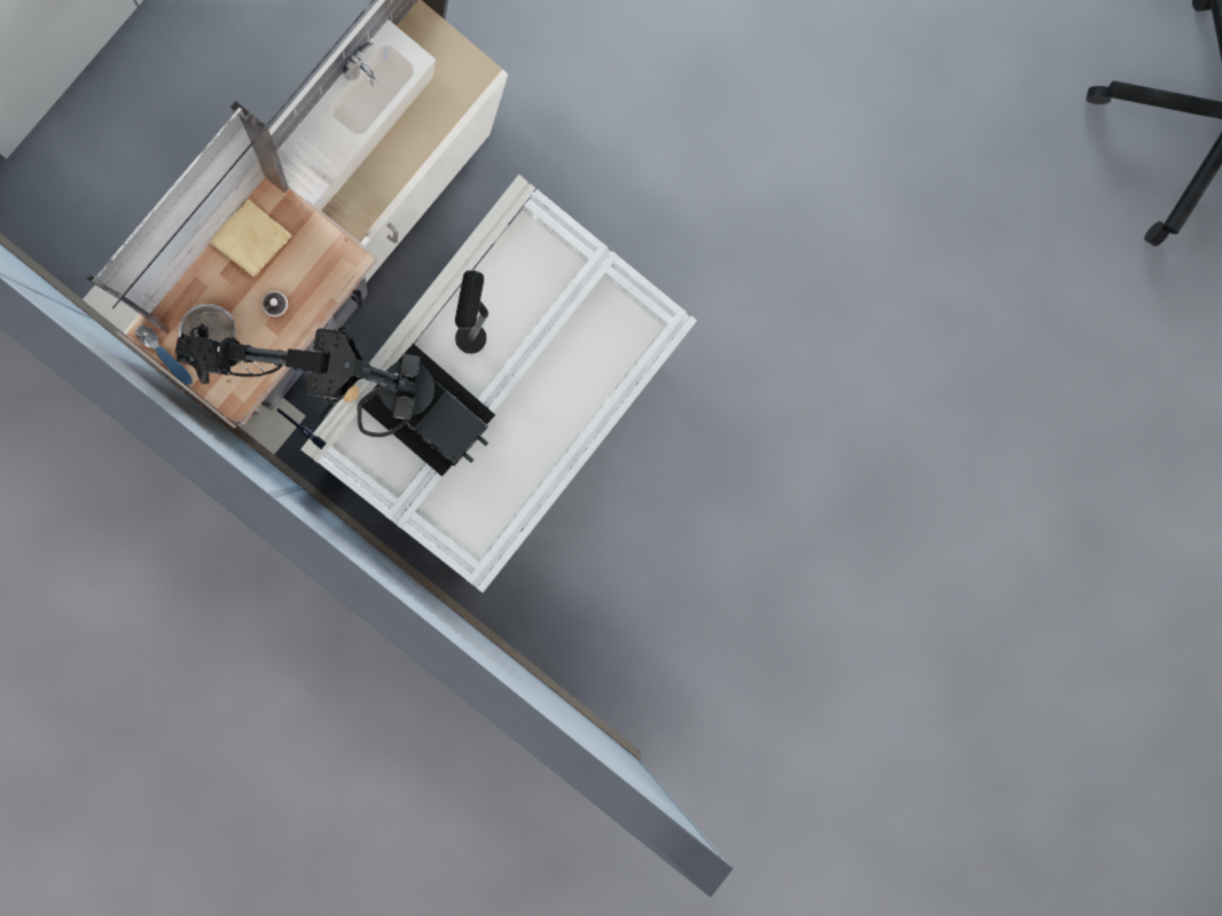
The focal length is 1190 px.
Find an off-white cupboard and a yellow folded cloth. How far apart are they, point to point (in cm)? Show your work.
Off-white cupboard: at (470, 130), depth ≈ 237.3 cm
Yellow folded cloth: at (252, 244), depth ≈ 214.6 cm
Offset in the image plane ≈ 47.2 cm
Depth offset = 237.3 − 214.6 = 22.7 cm
Distance = √(offset in the image plane² + depth offset²) = √(47.2² + 22.7²) = 52.4 cm
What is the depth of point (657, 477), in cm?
275.3
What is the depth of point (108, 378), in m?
1.909
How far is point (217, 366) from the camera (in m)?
1.878
